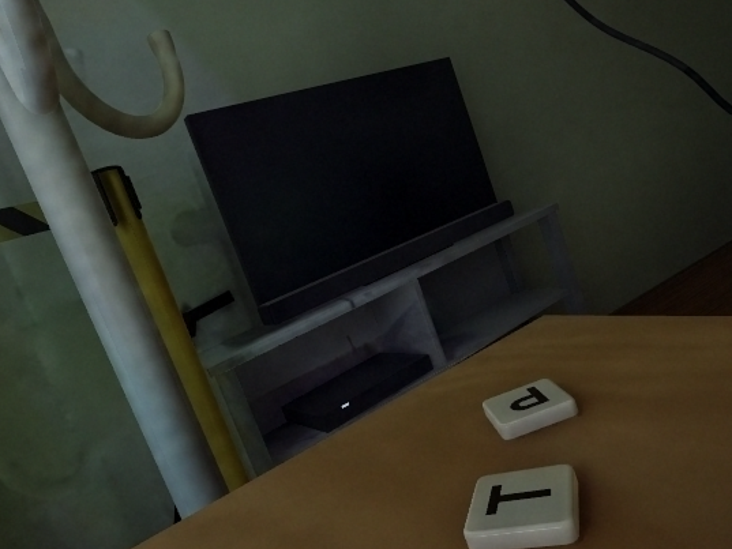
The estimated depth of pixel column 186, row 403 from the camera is 16 inches.
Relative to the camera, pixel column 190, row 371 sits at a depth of 42 inches.
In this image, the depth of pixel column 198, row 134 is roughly 58 inches.
